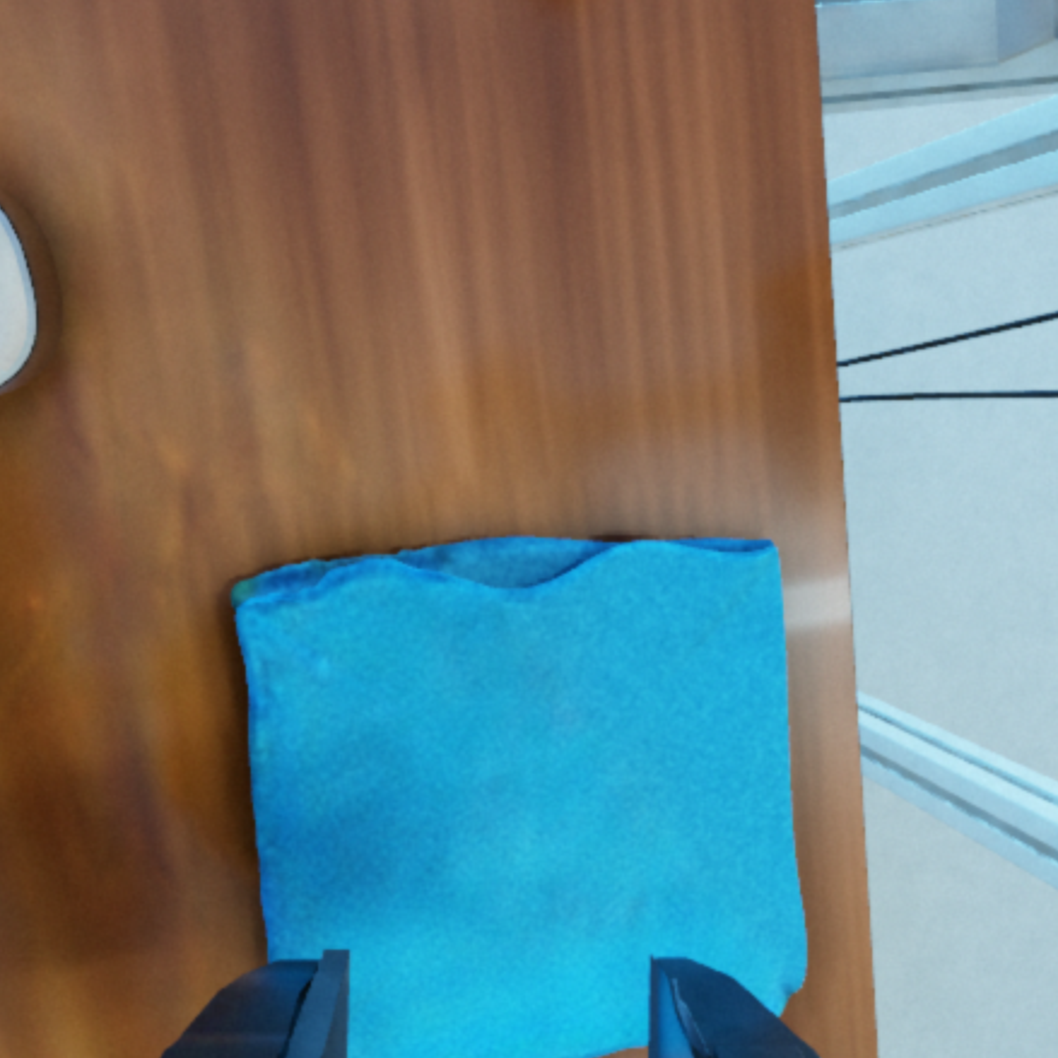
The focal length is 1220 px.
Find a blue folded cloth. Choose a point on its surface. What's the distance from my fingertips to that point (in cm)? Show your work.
Where the fingertips would meet: at (502, 1025), depth ≈ 19.5 cm
Blue folded cloth: at (439, 791), depth ≈ 23.3 cm
Forward = object depth − fingertip depth = 23.3 − 19.5 = 3.8 cm
Right of the fingertips ≈ -1.2 cm
Down from the fingertips ≈ -3.3 cm
Distance = √(forward² + right² + down²) = √(3.8² + (-1.2)² + (-3.3)²) = 5.2 cm
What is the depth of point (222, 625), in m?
0.226
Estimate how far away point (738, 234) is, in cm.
23.1
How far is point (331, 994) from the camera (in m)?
0.181
